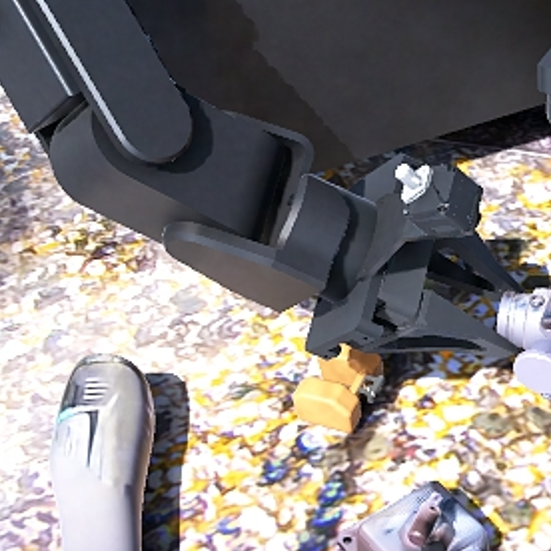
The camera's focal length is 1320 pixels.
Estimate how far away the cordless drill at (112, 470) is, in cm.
70.8
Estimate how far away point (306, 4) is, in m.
0.79
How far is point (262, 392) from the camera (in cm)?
77.0
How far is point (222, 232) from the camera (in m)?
0.65
